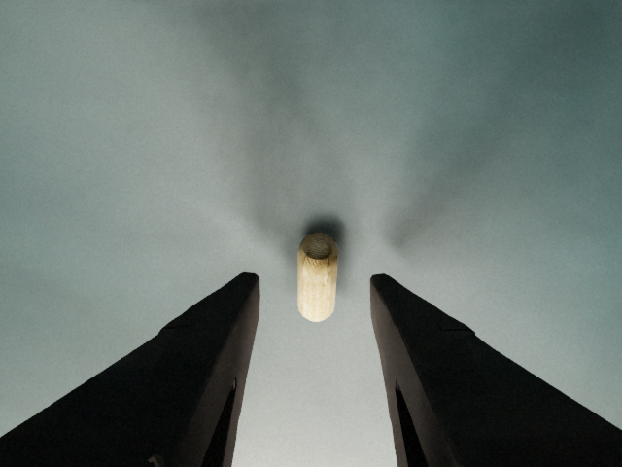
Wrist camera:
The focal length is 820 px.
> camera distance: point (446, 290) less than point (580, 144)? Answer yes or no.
no
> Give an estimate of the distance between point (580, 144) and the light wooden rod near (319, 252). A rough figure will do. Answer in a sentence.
The light wooden rod near (319, 252) lies at a distance from point (580, 144) of about 0.05 meters.
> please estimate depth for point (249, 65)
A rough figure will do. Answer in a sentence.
The distance between the lens and point (249, 65) is 0.13 meters.
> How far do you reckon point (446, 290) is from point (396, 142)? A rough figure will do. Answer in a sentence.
In the real scene, point (446, 290) and point (396, 142) are separated by 0.05 meters, point to point.
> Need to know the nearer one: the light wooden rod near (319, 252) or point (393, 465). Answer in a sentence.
Of the light wooden rod near (319, 252) and point (393, 465), the lower depth value goes to the light wooden rod near (319, 252).
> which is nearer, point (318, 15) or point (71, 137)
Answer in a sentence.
Out of point (318, 15) and point (71, 137), closest to the camera is point (318, 15).
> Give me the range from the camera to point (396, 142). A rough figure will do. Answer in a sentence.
The camera's distance to point (396, 142) comes out to 0.14 meters.
